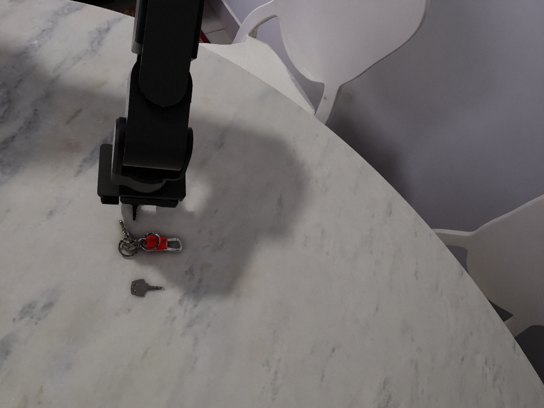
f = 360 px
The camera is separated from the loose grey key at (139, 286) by 50.9 cm.
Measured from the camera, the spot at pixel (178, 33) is 33.1 cm away.
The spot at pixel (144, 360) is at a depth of 48.3 cm.
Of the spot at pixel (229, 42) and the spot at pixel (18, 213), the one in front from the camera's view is the spot at pixel (18, 213).
